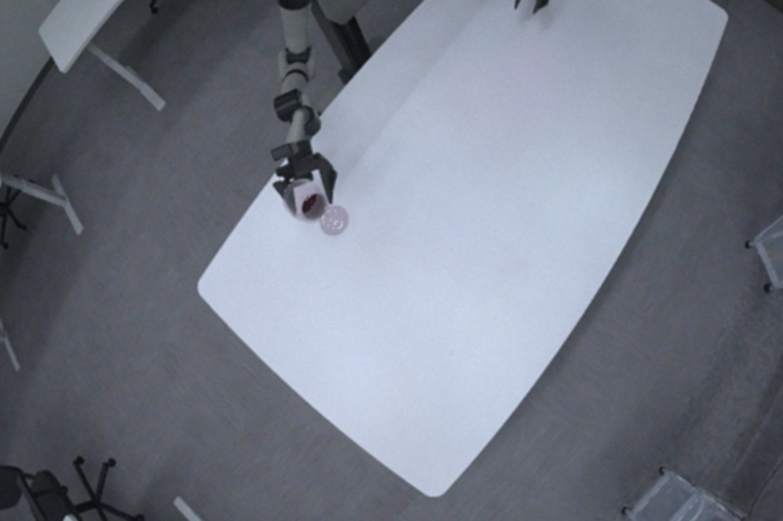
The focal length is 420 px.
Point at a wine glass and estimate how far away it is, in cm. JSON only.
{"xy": [302, 206], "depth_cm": 84.4}
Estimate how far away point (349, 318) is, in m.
0.924
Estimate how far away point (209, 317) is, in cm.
179.9
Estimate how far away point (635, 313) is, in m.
1.531
